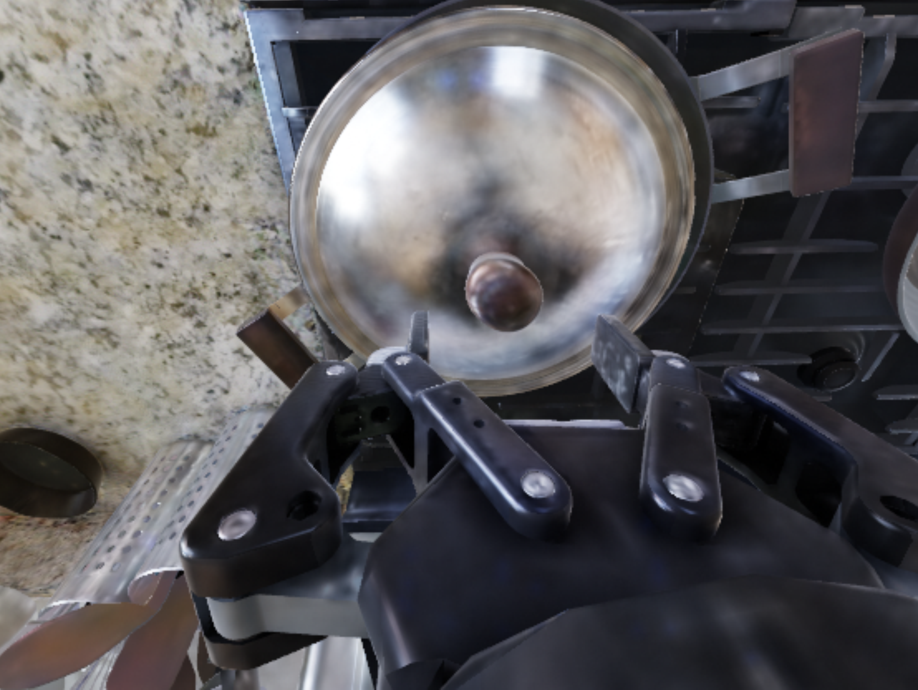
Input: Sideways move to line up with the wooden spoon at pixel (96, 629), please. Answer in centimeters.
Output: left by 31.8 cm
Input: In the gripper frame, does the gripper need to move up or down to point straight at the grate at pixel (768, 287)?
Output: down
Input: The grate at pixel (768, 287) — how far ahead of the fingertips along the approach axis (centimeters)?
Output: around 18.9 cm
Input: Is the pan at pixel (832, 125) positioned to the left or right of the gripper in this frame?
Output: right
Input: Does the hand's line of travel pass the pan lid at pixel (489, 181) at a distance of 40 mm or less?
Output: no
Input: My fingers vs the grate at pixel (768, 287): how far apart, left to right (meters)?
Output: right by 0.277 m
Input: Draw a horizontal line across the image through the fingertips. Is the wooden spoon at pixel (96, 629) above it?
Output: no
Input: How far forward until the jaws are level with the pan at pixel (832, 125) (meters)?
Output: around 0.060 m
